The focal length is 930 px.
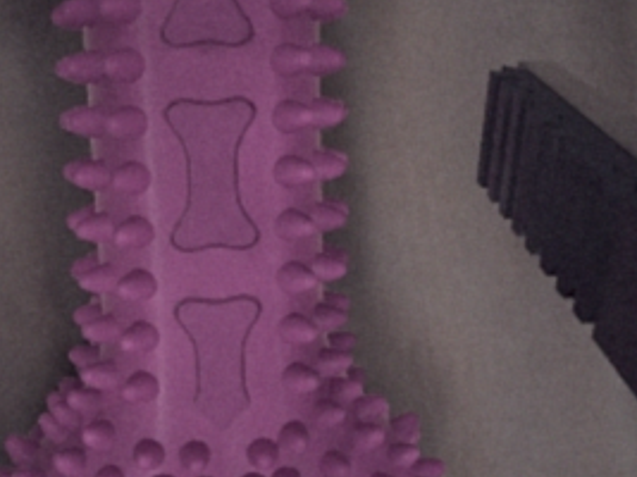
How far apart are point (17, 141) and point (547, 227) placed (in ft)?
0.250

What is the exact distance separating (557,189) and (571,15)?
0.211 feet

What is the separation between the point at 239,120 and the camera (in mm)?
102

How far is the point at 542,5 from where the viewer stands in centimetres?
13.4

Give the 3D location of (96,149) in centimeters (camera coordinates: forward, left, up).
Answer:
(10.7, 2.6, 1.0)

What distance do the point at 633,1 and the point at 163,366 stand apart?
0.084 meters

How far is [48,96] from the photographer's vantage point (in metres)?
0.125

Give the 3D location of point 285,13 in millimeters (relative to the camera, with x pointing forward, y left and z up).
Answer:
(101, 4, 24)

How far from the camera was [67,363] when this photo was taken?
0.431ft

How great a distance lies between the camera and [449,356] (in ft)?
0.463

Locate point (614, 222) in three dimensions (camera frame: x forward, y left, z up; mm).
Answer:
(69, -21, 1)

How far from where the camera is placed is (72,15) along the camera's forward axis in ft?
0.332

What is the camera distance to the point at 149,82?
0.331 feet

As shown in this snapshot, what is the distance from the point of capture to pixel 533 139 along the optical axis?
85 millimetres

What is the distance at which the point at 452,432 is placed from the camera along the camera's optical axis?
14.3 centimetres
